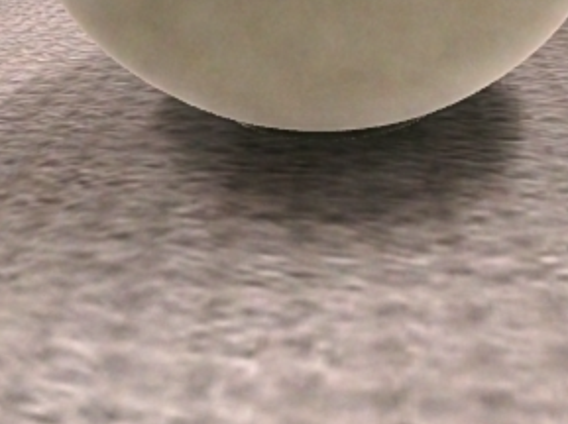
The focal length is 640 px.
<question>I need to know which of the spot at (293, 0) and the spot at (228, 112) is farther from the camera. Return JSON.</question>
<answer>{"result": "spot at (228, 112)"}</answer>
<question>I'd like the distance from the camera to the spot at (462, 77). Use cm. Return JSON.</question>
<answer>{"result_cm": 9.4}</answer>
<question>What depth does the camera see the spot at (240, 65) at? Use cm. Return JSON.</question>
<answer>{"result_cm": 8.7}</answer>
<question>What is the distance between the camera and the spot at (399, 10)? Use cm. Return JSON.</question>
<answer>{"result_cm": 7.7}</answer>
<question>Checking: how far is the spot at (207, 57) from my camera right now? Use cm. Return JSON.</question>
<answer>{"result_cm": 8.7}</answer>
